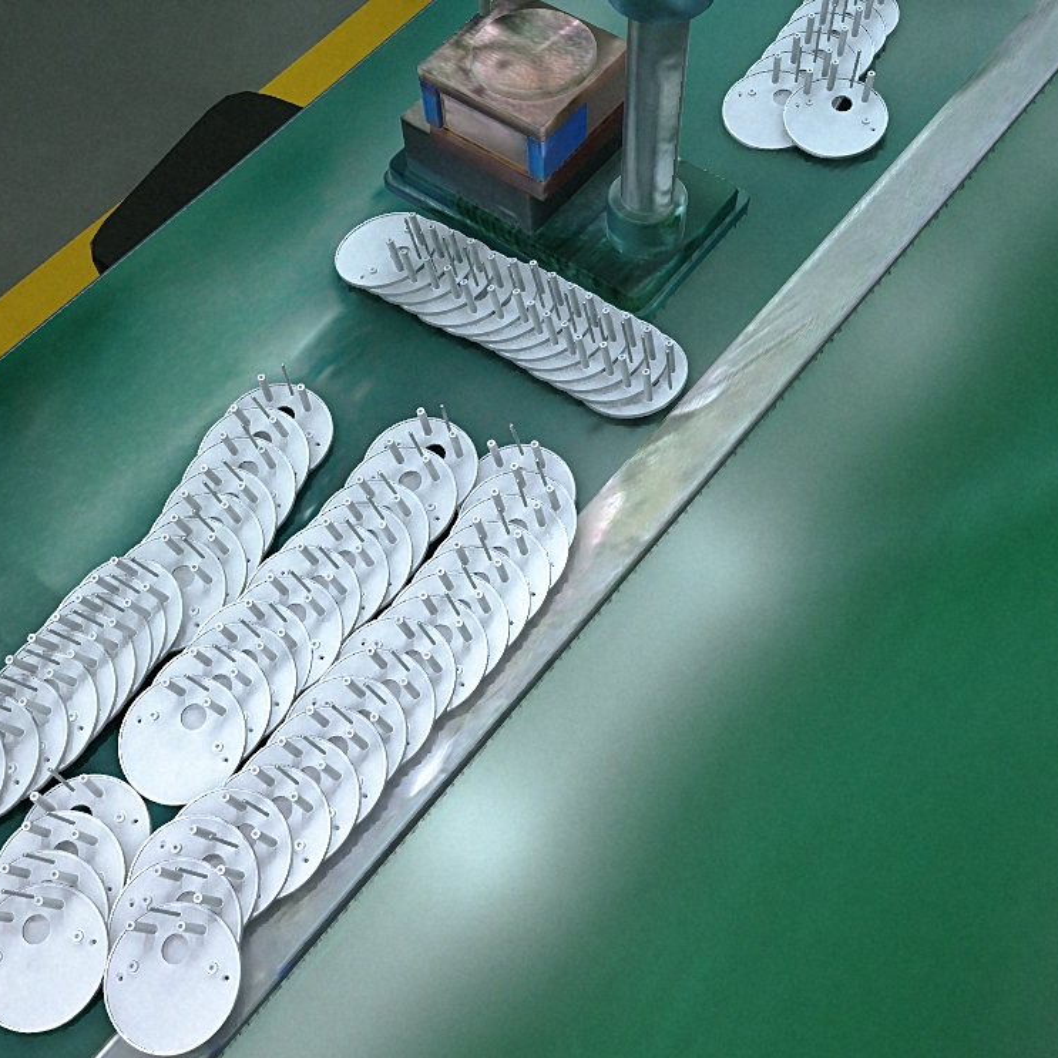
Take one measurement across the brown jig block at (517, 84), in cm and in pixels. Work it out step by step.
Real size ~ 11.1 cm
Edges: (442, 43), (612, 136)
Size in the image = sqrt((612 - 442)**2 + (136 - 43)**2) = 194 px
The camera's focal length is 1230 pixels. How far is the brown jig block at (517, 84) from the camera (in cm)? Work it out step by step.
Depth = focal length * real size / size in the image = 1230 * 11.1 / 194 = 70.4 cm
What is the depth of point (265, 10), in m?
2.05
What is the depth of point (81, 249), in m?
1.81
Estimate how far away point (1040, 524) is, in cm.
65.5
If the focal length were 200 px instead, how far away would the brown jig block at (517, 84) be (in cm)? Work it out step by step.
Depth = focal length * real size / size in the image = 200 * 11.1 / 194 = 11.4 cm
